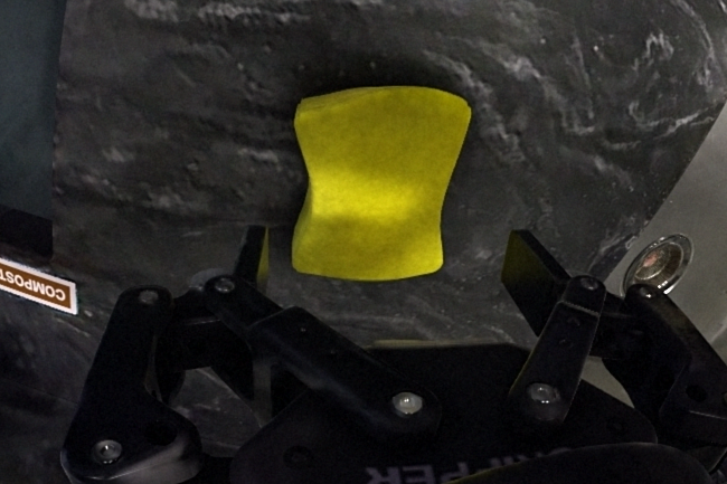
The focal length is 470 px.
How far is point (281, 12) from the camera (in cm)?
18.9
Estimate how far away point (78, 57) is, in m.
0.20
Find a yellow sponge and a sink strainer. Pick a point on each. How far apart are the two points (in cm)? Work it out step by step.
Yellow sponge: pixel (387, 148), depth ≈ 19.6 cm
Sink strainer: pixel (645, 267), depth ≈ 50.3 cm
Offset across the image ≈ 41.3 cm
Depth offset = 50.3 - 19.6 = 30.7 cm
Distance = √(offset across the image² + depth offset²) = √(41.3² + 30.7²) = 51.5 cm
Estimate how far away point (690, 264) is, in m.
0.48
